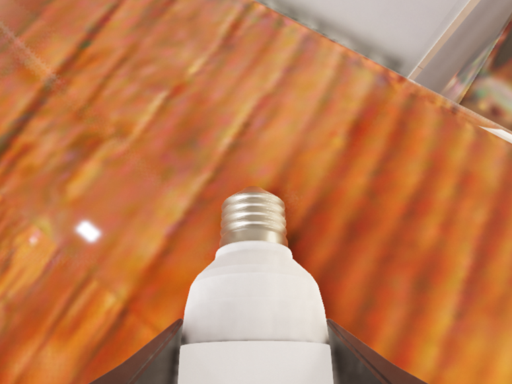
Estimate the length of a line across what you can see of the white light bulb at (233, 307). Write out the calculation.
Real size ≈ 4.2 cm
Endpoints: (185, 307), (323, 307)
Size in the image = 323 - 185 = 138 px
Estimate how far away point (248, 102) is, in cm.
16.5
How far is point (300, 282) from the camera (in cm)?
9.3
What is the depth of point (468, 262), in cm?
13.9
